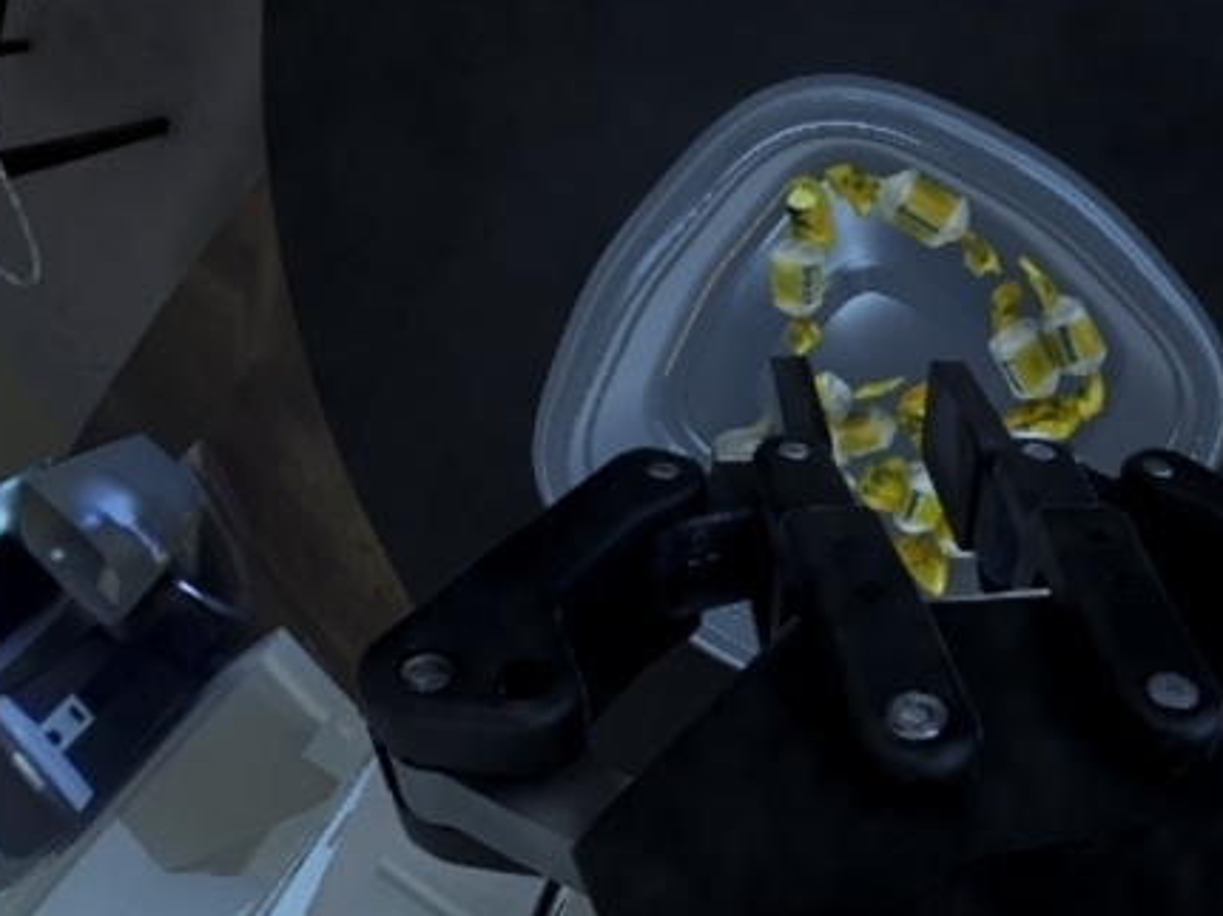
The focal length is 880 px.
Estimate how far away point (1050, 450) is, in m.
0.126
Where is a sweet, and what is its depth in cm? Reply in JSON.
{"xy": [803, 265], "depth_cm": 25.4}
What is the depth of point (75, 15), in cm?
111.0
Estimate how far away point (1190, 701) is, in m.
0.069
